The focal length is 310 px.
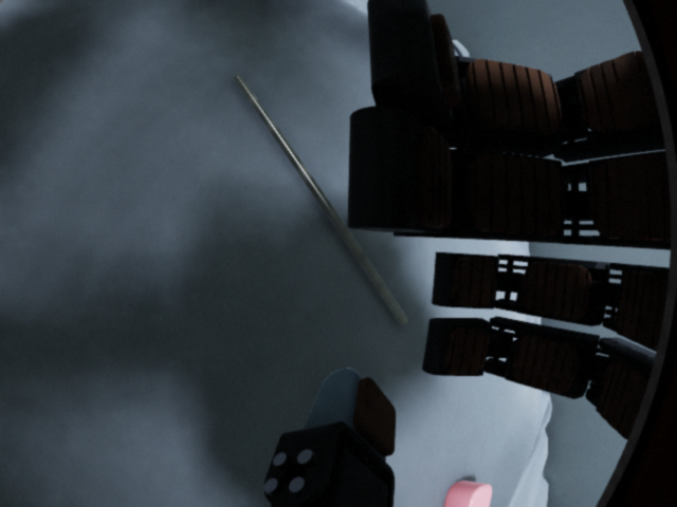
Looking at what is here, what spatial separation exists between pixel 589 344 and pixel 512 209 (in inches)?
2.40

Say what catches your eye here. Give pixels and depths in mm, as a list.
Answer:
- metal chopstick [307,179]: 164 mm

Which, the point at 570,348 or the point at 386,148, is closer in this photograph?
the point at 386,148

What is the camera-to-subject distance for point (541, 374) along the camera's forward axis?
85mm

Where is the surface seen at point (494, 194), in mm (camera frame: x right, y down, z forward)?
(34, -13, 61)

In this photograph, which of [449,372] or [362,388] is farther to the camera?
[449,372]

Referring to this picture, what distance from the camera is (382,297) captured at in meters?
0.181

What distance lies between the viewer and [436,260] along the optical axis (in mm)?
109

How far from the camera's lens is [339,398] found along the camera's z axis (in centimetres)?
7.7

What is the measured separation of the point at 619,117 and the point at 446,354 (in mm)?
90

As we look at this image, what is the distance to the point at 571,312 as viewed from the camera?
0.079 meters

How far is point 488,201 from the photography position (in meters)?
0.061

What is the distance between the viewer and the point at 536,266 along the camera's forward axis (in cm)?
9.1

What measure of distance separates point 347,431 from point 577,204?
8.1cm

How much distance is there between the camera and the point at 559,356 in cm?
8.0

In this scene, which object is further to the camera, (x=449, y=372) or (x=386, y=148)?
(x=449, y=372)

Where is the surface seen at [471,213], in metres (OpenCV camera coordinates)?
(0.029, -0.009, 0.062)

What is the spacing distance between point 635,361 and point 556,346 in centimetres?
3.1
